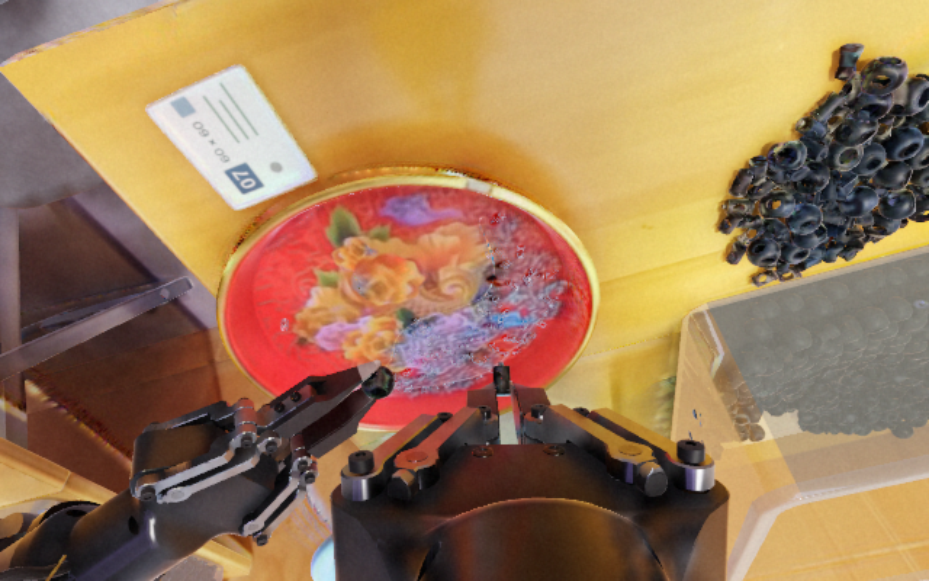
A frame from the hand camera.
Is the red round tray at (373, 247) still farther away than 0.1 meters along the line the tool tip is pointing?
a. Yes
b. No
b
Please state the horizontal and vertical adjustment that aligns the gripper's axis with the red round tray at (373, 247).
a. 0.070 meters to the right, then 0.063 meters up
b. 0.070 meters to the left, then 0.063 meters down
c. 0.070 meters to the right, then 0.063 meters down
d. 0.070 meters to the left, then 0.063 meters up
d
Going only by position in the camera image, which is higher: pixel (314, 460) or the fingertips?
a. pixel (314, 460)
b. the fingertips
b
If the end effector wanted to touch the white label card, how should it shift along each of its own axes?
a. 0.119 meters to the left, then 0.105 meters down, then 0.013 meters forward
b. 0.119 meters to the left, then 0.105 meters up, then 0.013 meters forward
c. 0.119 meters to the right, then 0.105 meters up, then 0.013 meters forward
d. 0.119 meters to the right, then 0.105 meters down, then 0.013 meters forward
b
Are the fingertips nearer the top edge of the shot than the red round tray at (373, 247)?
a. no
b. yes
a
